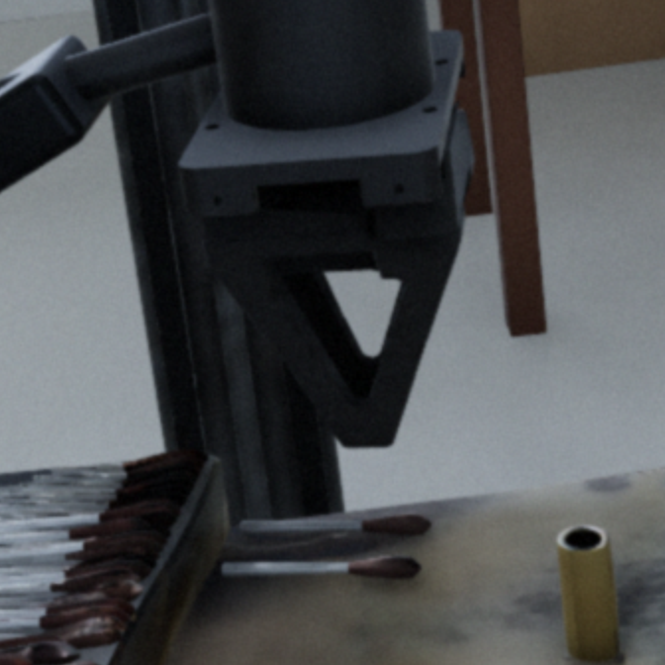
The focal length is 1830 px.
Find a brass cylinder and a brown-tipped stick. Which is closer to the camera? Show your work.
Brass cylinder: at (596, 592), depth ≈ 45.3 cm
Brown-tipped stick: at (412, 525), depth ≈ 53.2 cm
Comparison: 45.3 < 53.2
Closer: brass cylinder
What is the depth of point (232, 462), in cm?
109.3
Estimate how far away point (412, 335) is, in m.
0.490
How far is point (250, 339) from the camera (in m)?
1.066
